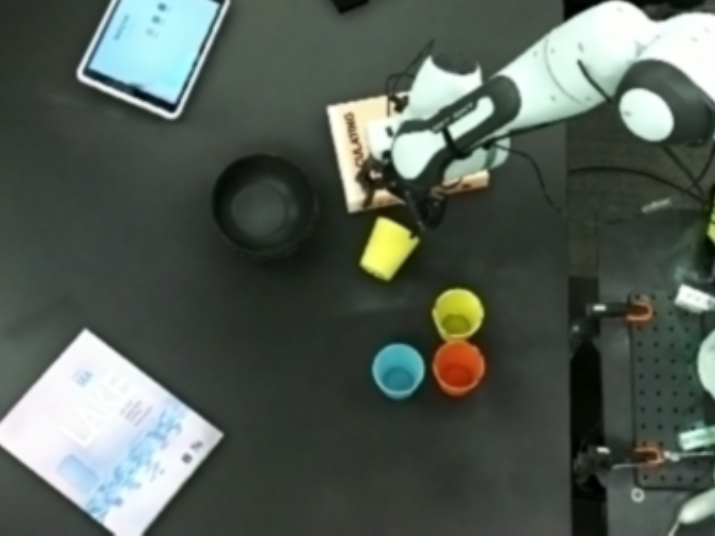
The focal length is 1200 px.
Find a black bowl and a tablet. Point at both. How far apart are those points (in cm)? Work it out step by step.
Black bowl: at (270, 213), depth: about 199.8 cm
Tablet: at (132, 59), depth: about 208.1 cm
Offset in the image plane: about 36.5 cm
Depth offset = 208.1 - 199.8 = 8.3 cm
Total distance = sqrt(offset in the image plane^2 + depth offset^2) = sqrt(36.5^2 + 8.3^2) = 37.4 cm
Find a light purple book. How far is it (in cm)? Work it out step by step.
Location: (121, 427)
Edge pixels: (37, 381), (177, 490)
Span in pixels = sqrt((177 - 37)^2 + (490 - 381)^2) = 177 px
Real span: about 28.6 cm
Depth = focal length * real span / span in pixels = 1200 * 28.6 / 177 = 193.9 cm
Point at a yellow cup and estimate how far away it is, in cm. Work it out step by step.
Location: (388, 247)
Edge pixels: (370, 272), (401, 225)
Span in pixels = sqrt((401 - 370)^2 + (272 - 225)^2) = 56 px
Real span: about 9.2 cm
Depth = focal length * real span / span in pixels = 1200 * 9.2 / 56 = 197.1 cm
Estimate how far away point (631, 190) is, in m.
2.871
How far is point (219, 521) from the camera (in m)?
1.811
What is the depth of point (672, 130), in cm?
134.4
